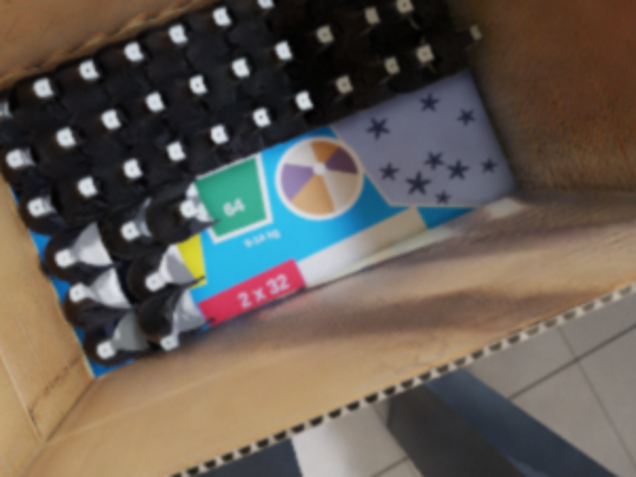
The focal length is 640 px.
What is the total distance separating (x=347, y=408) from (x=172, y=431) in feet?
0.357

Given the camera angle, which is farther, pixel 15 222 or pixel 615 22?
pixel 15 222

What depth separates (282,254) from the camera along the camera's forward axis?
0.597 metres

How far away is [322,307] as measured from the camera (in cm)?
49.7

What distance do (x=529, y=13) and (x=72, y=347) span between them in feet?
1.506

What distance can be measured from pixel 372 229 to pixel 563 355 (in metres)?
0.920

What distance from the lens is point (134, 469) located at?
0.311 meters

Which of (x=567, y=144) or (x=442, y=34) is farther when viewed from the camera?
(x=442, y=34)

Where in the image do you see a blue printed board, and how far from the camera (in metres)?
(292,191), 0.595 metres

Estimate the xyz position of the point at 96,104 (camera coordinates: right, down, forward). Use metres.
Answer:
(-0.195, -0.118, 0.544)

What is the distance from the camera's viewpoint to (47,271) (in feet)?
1.850

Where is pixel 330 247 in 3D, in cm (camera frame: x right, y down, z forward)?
(1.1, 0.9, 60.4)

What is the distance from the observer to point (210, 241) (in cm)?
58.6

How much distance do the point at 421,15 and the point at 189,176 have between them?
249 mm

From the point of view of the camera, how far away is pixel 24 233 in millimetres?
545

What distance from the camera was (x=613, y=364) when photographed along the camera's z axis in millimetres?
1395

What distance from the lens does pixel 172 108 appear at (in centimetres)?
53.9
